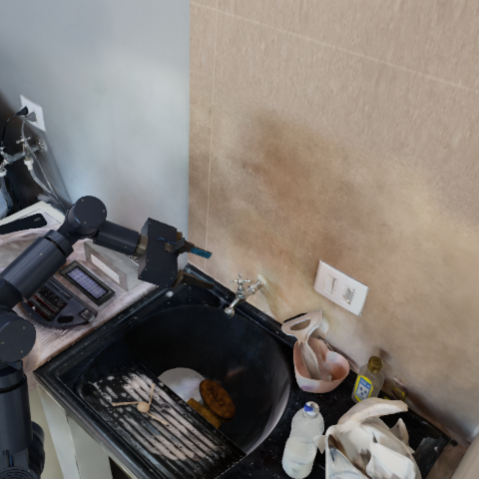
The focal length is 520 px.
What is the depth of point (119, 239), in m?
1.100
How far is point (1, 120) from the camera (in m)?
1.998
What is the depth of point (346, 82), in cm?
91.7
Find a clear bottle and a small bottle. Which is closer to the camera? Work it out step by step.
Clear bottle: at (296, 451), depth ≈ 100.8 cm
Small bottle: at (364, 384), depth ≈ 115.8 cm
Compare the depths: 100.8 < 115.8
Closer: clear bottle
